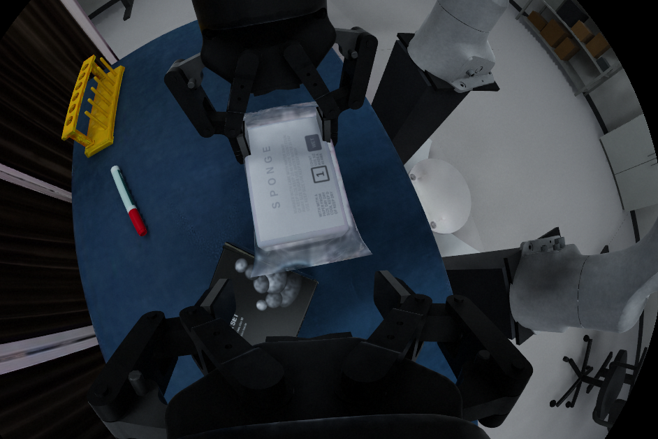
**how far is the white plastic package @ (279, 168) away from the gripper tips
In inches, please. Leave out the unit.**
3.6

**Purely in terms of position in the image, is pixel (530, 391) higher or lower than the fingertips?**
lower

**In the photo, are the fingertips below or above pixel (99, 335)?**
above

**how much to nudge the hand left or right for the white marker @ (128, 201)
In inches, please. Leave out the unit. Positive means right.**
-10.8

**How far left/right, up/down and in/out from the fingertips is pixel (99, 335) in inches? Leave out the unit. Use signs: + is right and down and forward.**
(-14.3, 7.0, 5.5)

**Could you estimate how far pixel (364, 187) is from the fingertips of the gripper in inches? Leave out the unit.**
9.3

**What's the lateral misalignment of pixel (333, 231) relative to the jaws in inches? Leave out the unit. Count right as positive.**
0.9

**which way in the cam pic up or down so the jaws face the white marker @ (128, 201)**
up

